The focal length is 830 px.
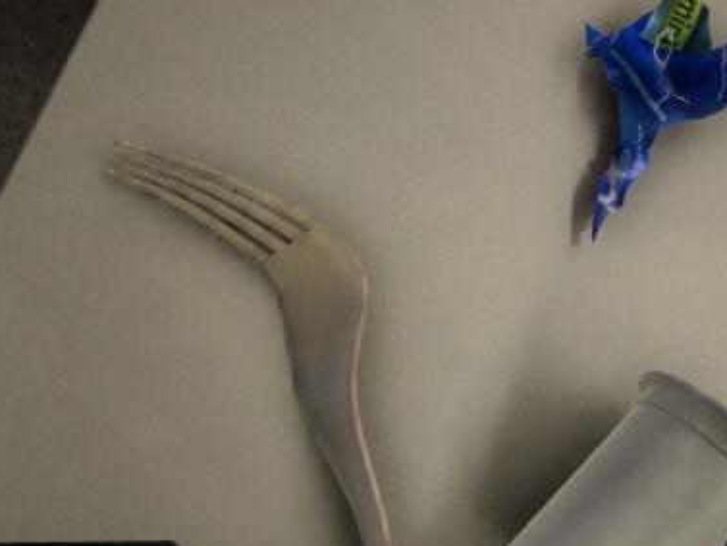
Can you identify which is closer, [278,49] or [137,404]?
[137,404]

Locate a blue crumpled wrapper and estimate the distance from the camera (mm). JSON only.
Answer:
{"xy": [658, 45], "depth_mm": 202}

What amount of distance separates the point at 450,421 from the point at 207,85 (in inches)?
4.00

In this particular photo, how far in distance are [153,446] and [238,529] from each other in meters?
0.026

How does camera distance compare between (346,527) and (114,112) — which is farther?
(114,112)

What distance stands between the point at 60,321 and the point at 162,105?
0.058m

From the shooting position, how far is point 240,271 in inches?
7.60

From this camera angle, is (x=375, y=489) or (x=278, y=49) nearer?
(x=375, y=489)

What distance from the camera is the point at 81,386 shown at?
18.3 centimetres

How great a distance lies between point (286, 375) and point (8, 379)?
0.060 m

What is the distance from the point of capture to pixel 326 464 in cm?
17.9

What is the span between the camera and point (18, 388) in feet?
0.597

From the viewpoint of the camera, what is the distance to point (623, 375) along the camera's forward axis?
188mm

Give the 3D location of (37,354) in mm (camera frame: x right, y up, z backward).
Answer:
(-72, -18, -185)

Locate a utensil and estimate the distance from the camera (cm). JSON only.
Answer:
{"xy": [324, 307], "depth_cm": 18.5}

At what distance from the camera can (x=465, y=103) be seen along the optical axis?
0.210 m

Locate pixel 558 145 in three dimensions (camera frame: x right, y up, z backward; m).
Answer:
(0.049, 0.032, -0.207)

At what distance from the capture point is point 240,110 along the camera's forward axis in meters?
0.207

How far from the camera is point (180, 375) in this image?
184 millimetres
